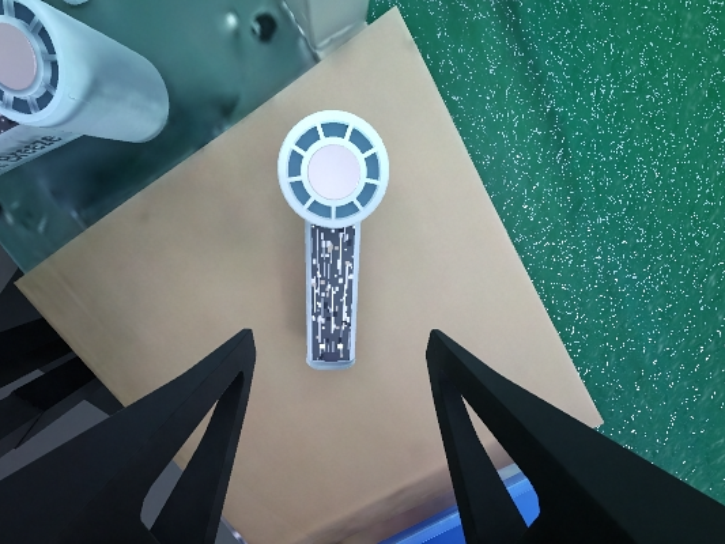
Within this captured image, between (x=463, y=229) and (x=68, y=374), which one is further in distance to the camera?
(x=68, y=374)

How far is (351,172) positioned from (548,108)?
0.183 metres

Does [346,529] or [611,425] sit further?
[611,425]

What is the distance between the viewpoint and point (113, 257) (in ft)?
0.644

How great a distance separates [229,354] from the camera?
0.084 m

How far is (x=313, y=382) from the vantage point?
22.7cm

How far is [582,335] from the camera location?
26.3 cm

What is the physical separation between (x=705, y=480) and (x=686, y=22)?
402mm

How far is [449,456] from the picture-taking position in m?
0.094

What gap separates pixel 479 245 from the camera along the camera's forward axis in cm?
21.7

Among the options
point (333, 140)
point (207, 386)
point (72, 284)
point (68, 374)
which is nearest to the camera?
point (207, 386)

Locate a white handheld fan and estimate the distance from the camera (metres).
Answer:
[332,203], 0.139 metres

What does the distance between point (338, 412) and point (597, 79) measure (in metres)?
0.316

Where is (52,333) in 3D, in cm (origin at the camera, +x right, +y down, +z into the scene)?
(-53.9, 10.7, 48.0)

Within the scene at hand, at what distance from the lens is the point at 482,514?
0.081 m

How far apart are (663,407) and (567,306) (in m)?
0.141

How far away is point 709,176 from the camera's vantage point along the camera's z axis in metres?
0.243

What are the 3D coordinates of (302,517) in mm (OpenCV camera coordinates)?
(-53, 211, 250)
